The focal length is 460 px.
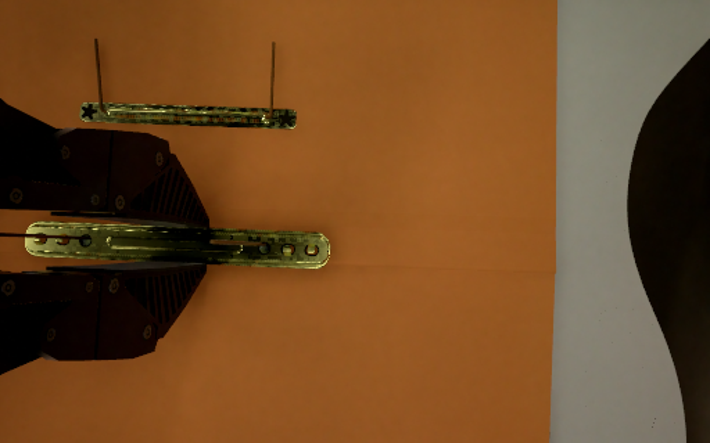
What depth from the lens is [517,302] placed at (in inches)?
7.91

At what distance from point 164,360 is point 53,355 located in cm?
10.3

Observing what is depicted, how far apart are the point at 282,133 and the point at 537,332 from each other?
145 millimetres

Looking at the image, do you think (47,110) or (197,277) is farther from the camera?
(47,110)

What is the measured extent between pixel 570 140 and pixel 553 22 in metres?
0.054

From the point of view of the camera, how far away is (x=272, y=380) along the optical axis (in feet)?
0.672

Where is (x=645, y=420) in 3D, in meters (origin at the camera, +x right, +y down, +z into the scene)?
(0.125, 0.086, 0.196)

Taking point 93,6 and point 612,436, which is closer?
point 612,436

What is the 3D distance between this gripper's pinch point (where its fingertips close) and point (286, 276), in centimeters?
5.0

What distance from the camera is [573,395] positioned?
0.199 m

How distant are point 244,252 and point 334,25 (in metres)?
0.113

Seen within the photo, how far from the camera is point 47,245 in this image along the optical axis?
0.205m

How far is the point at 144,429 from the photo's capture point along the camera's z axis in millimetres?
207

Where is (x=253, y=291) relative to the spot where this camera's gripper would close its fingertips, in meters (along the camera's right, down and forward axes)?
(0.033, 0.022, 0.004)

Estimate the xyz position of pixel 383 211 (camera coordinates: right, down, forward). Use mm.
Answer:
(13, -5, 207)

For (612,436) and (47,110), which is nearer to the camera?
(612,436)

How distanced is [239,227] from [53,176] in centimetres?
9.7

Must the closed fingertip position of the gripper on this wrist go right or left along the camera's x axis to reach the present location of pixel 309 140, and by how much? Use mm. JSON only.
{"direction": "right", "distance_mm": 58}

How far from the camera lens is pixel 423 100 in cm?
20.9

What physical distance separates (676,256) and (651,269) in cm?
2.4

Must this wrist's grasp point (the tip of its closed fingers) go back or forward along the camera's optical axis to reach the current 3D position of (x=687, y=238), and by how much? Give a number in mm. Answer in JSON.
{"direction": "forward", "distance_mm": 58}

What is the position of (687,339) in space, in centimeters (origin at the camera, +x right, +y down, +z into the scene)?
(17.8, 6.4, 24.5)

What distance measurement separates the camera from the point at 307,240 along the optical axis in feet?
0.658

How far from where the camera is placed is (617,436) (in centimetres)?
19.7

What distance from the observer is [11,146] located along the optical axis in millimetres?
103
